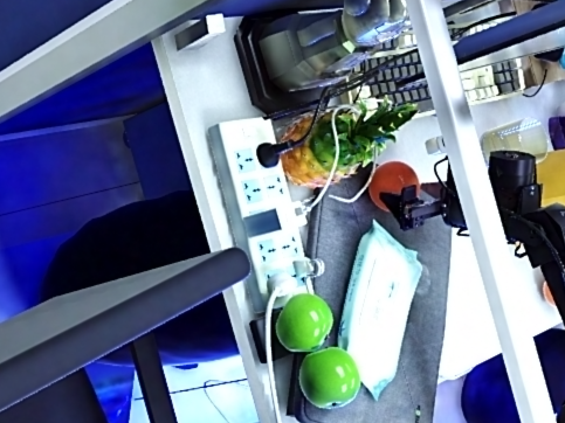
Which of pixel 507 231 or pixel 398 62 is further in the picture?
pixel 398 62

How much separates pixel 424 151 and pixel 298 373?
0.476 m

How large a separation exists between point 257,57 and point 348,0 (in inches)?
7.63

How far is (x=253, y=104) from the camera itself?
1452 millimetres

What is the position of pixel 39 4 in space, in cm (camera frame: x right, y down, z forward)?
(-34.6, -29.6, 151.9)

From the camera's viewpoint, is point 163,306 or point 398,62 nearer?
point 163,306

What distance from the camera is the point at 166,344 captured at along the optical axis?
1686 mm

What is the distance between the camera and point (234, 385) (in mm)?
2261

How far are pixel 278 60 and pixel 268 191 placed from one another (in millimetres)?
180

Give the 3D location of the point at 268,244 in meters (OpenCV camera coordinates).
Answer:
(-0.018, 0.045, 1.387)

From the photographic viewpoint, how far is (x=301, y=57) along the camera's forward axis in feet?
4.601

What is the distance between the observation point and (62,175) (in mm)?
2099

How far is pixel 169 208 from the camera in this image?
172.1 centimetres

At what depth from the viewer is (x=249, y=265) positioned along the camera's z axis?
1172 mm

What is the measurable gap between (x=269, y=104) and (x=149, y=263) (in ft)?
1.195

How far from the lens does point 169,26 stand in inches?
52.68

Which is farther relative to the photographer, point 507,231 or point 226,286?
point 507,231
